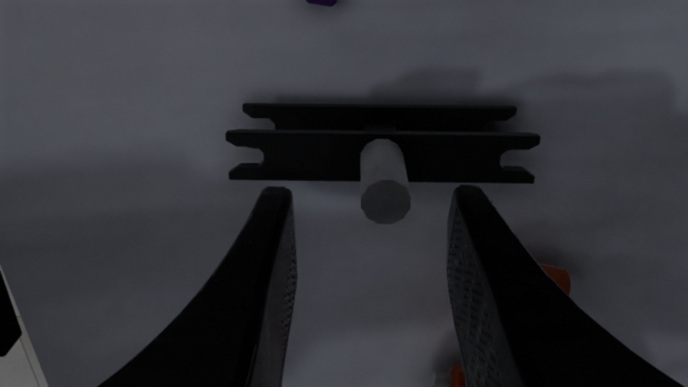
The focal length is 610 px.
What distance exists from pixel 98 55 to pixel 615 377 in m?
0.173

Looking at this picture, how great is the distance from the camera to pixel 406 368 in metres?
0.243

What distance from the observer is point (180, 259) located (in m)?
0.223

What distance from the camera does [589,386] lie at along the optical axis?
8.1cm

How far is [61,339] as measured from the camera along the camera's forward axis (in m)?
0.240

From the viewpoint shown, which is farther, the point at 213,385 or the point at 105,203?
the point at 105,203

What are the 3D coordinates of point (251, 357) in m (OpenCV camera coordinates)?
(-0.013, 0.024, 0.088)

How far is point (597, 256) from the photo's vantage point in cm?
21.9

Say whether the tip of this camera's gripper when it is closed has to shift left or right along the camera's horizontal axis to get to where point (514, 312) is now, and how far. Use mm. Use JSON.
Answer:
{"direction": "right", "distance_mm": 21}

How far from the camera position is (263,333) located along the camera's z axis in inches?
3.85

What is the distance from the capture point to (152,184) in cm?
21.1

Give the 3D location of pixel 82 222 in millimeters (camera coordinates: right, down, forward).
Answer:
(-94, 10, 218)

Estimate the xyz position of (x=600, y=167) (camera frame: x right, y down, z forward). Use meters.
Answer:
(0.087, -0.009, 0.205)

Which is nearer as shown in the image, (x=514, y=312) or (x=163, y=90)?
(x=514, y=312)

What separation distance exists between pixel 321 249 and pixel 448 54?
3.23 inches

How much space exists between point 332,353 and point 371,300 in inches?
1.16

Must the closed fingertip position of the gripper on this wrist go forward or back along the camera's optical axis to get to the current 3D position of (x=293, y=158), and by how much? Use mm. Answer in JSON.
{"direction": "forward", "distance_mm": 31}

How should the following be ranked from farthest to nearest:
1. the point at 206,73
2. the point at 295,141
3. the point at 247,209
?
the point at 247,209
the point at 206,73
the point at 295,141

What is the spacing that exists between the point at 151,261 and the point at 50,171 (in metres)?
0.047

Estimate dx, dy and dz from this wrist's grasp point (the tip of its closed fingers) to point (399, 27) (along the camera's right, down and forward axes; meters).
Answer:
(0.011, -0.058, 0.045)

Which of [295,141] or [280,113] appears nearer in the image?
[295,141]

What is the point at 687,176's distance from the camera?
0.206m

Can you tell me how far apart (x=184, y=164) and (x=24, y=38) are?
0.204 ft

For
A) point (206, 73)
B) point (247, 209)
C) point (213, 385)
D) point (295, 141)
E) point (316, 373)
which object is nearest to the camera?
point (213, 385)

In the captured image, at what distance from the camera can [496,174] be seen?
0.174 meters

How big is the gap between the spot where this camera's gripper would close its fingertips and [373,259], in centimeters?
8.2

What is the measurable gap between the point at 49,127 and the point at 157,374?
148 mm
